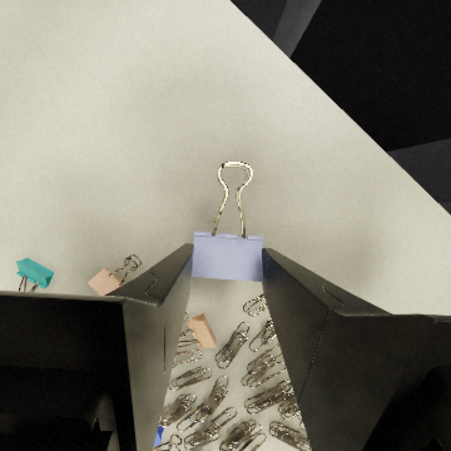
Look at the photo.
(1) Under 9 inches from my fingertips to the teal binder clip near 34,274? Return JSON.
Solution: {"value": true}
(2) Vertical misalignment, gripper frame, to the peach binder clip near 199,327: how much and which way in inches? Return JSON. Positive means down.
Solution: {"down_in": 2.3}
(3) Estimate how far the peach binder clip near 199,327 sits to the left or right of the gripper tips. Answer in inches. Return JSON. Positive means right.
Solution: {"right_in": -0.5}
